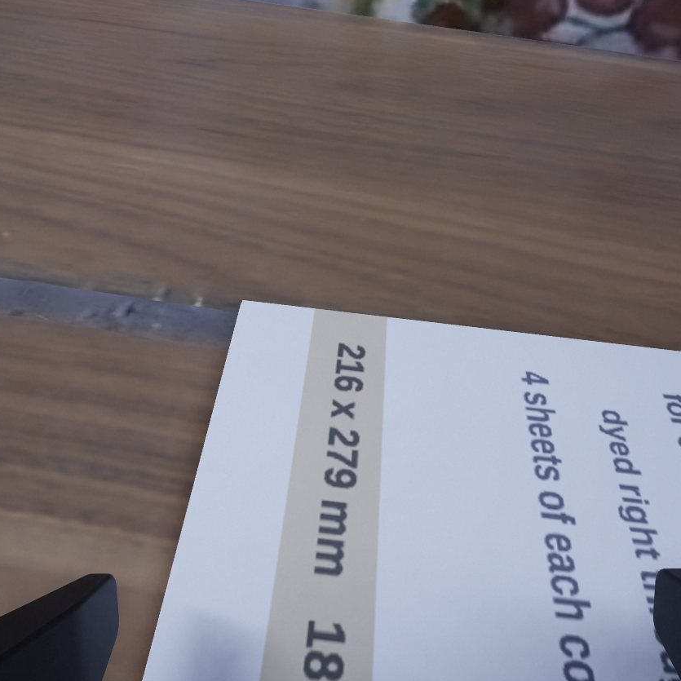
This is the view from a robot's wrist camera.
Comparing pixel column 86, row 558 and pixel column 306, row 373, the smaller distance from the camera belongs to pixel column 86, row 558.
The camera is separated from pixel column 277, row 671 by 12.5 centimeters.
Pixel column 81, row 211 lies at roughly 23.7 centimeters from the camera.
